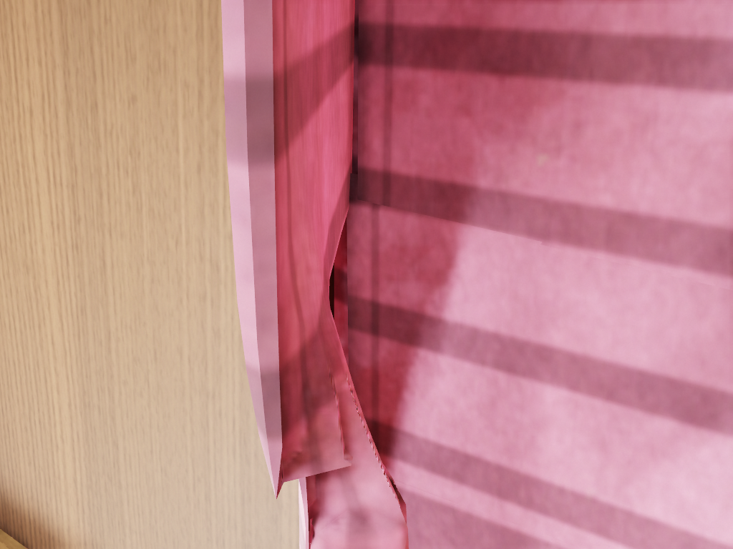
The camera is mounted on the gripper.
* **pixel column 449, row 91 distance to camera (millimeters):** 144
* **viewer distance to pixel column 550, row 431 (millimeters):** 149
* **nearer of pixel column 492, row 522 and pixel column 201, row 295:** pixel column 492, row 522
